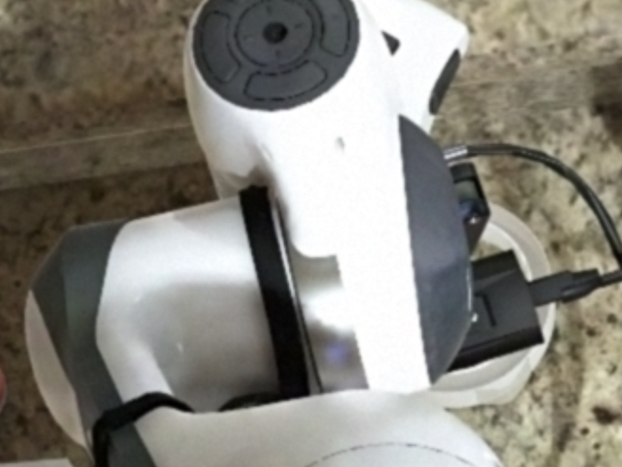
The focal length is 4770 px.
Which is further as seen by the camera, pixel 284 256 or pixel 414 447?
pixel 284 256

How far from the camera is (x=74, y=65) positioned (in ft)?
7.381

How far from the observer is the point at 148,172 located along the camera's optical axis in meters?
2.356

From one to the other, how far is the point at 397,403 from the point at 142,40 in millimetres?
540

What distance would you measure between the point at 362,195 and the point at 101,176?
457mm

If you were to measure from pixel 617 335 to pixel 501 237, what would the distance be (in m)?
0.074

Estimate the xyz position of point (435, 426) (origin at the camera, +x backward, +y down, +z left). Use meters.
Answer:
(-1.727, 0.070, -0.045)

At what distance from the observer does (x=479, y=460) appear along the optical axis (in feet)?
5.642

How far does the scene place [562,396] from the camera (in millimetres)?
2299

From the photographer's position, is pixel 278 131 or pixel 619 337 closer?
pixel 278 131

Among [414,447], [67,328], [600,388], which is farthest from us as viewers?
[600,388]

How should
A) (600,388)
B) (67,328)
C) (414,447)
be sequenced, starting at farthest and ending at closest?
(600,388), (67,328), (414,447)

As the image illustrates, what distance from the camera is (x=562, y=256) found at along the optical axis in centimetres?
232.0

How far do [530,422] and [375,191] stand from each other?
15.70 inches

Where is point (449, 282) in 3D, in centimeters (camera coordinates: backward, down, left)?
(-193.0, 2.0, -5.6)

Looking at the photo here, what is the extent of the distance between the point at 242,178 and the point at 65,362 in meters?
0.122

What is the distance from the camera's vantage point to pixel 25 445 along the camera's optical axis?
7.612 ft

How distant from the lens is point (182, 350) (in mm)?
1919

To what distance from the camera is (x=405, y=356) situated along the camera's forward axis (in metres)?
1.929

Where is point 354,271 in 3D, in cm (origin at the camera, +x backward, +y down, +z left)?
(-191.7, 1.5, -1.7)

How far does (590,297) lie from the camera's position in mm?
2312

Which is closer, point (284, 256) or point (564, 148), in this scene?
point (284, 256)

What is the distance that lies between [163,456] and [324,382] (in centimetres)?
15.7
